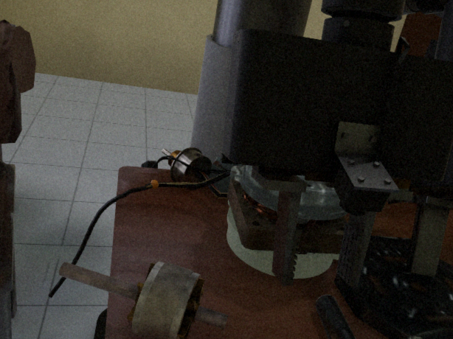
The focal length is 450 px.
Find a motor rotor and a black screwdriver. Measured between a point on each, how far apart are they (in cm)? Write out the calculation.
Motor rotor: at (158, 322), depth ≈ 28.6 cm
Black screwdriver: at (331, 322), depth ≈ 34.3 cm
Difference across the image ≈ 12.1 cm
Depth difference = 34.3 - 28.6 = 5.7 cm
Total distance = √(difference across the image² + depth difference²) = √(12.1² + 5.7²) = 13.4 cm
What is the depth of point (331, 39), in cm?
26.4
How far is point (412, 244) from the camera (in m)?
0.428
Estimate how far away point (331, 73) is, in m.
0.254
